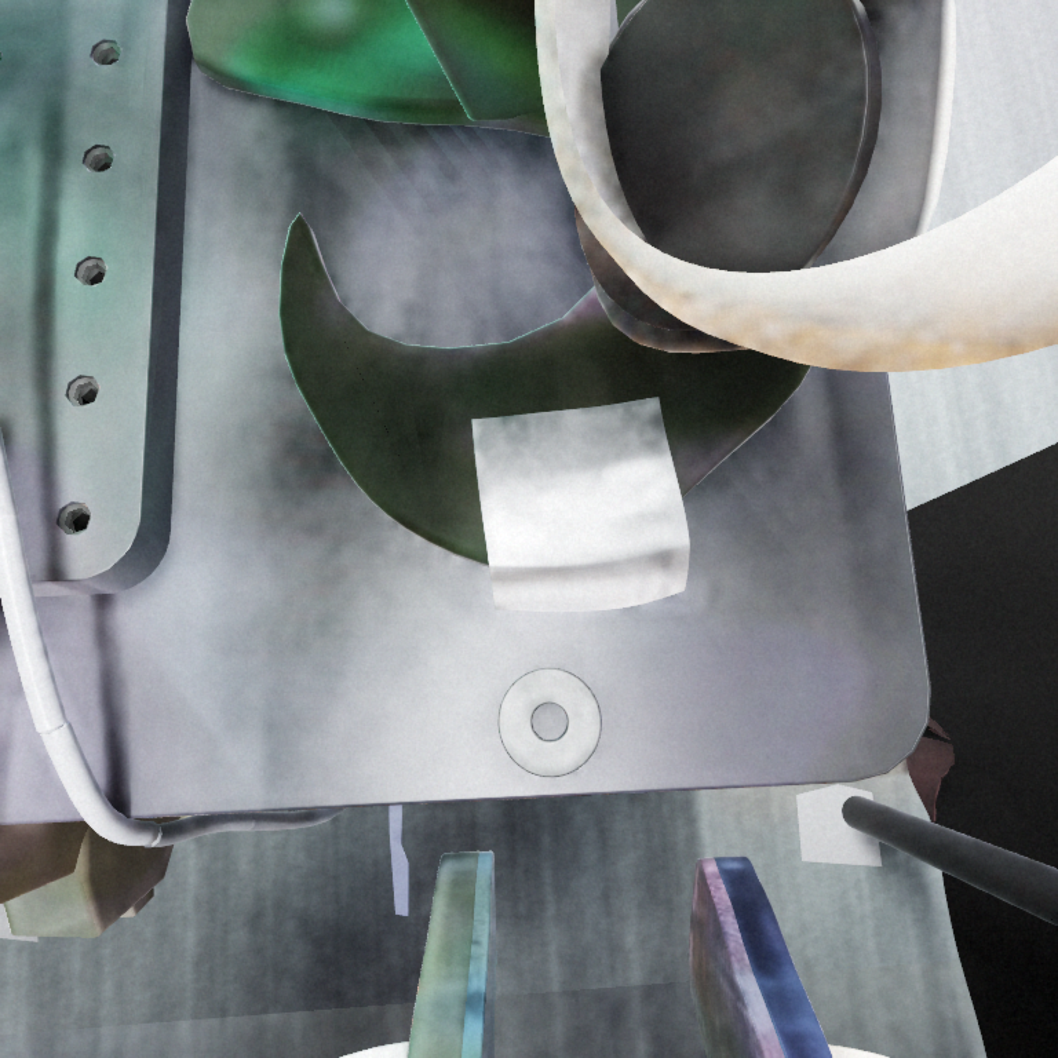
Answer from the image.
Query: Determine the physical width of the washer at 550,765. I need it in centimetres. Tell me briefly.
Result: The estimated width of the washer at 550,765 is 2.0 centimetres.
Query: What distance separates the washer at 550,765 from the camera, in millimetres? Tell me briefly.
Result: Looking through the camera, the washer at 550,765 is about 145 millimetres away.
